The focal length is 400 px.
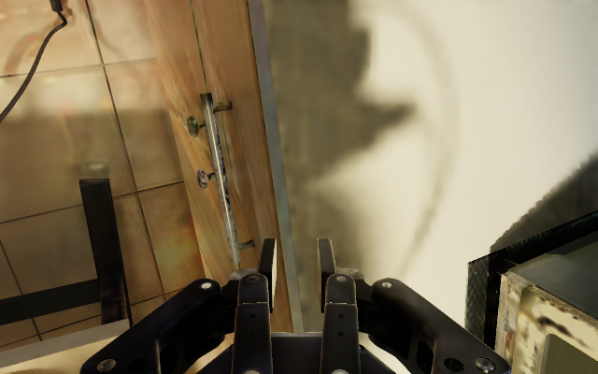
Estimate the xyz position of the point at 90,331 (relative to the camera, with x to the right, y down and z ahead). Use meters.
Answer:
(-0.241, 0.167, 0.463)

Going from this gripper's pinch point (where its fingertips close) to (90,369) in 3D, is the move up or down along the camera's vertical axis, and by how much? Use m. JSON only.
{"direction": "down", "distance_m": 0.019}

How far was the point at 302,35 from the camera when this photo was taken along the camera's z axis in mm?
283

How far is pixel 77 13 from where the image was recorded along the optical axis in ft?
3.246

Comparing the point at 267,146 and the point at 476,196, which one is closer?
the point at 267,146

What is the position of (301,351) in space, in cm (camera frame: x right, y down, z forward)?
(0.1, 5.4, 13.3)

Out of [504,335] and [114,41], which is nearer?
[504,335]

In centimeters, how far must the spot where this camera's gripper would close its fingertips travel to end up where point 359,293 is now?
5.5

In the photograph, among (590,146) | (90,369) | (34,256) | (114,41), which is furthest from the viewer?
(34,256)

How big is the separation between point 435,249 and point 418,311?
0.892 feet

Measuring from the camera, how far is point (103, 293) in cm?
100.7

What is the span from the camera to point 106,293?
1.006m

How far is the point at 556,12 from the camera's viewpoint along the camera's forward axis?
0.377m

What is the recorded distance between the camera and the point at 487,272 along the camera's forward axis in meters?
0.446

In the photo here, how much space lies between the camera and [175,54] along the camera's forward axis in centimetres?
69.2

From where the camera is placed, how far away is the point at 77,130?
3.486ft

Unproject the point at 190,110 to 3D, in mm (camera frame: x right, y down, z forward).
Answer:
(-187, -131, 689)

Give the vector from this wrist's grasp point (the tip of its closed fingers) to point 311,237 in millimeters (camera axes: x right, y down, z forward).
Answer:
(11, 6, 120)

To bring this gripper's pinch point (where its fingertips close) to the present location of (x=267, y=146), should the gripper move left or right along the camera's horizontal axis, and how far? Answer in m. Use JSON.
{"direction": "left", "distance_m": 0.026}

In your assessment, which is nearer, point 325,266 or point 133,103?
point 325,266

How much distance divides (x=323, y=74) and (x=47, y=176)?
3.381ft

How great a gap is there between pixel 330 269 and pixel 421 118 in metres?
0.214

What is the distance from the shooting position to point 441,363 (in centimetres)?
12.4

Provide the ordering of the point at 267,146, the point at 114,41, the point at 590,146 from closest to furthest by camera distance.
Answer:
the point at 267,146 < the point at 590,146 < the point at 114,41

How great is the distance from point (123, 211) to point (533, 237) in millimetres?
1055

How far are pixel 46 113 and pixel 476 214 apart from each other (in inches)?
41.34

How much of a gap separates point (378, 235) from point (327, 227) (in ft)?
0.184
